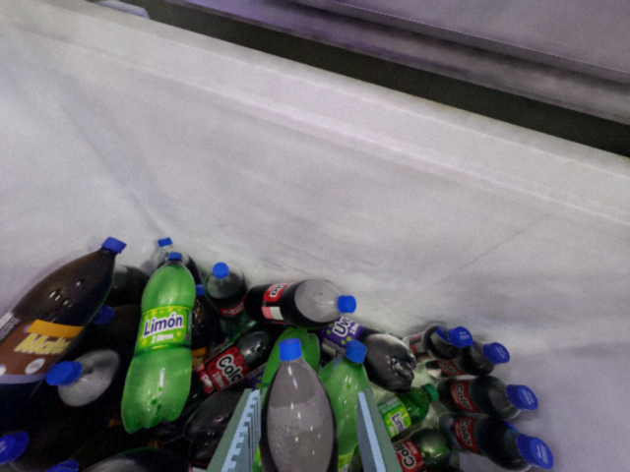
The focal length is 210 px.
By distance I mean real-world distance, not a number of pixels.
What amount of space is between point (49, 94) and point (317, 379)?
539mm

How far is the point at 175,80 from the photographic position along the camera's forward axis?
212mm

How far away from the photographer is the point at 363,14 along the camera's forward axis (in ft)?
0.57

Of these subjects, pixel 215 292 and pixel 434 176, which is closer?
pixel 434 176

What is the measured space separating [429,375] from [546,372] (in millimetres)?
218

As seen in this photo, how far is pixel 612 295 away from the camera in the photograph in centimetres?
21.7

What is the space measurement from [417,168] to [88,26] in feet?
1.20

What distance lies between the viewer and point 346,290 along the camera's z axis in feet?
1.42

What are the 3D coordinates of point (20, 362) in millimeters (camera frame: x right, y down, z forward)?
(-386, 166, 276)

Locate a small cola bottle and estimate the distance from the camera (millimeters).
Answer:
(484, 402), 338 millimeters

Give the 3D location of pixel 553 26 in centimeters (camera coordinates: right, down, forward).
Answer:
(14.2, -12.5, 12.5)

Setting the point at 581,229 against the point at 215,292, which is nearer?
the point at 581,229

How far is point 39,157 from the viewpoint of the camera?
0.32m

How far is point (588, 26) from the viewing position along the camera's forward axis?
0.394 ft

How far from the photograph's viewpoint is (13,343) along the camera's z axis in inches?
10.79

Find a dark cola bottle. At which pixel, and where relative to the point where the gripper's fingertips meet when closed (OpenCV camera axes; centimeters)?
(265, 307), offset (-10.7, 7.3, 36.8)

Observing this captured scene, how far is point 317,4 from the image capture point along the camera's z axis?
17.8cm

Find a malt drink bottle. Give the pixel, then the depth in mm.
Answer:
[41,330], 290 mm

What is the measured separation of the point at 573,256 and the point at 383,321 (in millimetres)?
344

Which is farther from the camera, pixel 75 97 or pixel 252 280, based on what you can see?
pixel 252 280
